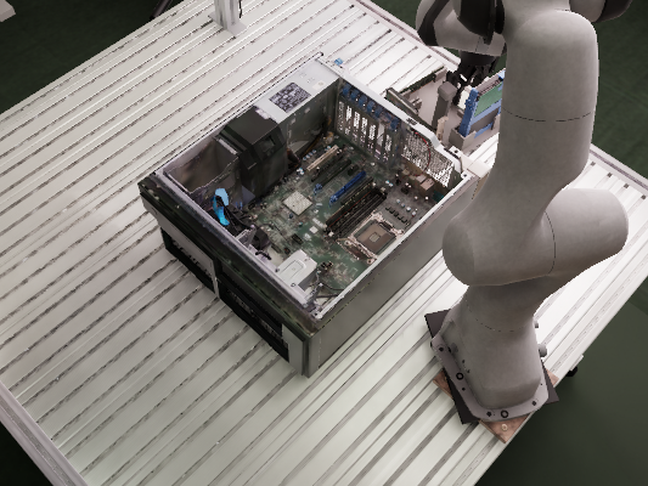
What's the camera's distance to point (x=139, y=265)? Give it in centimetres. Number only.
135
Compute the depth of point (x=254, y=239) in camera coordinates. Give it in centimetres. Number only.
127
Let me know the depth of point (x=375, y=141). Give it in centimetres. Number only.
141
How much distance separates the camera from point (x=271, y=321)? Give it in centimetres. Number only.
117
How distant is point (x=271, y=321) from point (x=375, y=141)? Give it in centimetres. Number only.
45
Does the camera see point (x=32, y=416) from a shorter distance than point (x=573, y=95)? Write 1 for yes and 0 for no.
0
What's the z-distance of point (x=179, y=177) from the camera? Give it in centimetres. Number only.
129
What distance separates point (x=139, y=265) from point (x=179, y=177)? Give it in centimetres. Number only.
19
